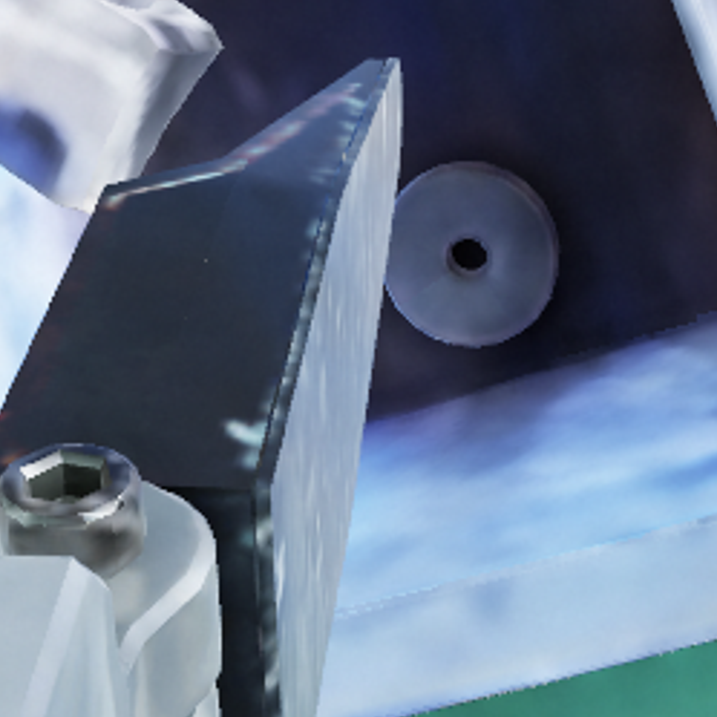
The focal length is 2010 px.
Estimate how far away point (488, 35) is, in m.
0.305
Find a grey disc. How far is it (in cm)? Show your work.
Location: (513, 251)
Endpoints: (470, 161), (470, 345)
Apparent span = 345 - 161 = 184 px
Real span ≈ 2.9 cm
Depth = focal length · real span / apparent span = 2010 · 2.9 / 184 = 31.7 cm
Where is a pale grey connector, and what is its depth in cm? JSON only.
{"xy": [131, 56], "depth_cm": 21.6}
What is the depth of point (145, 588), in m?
0.071
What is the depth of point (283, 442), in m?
0.082
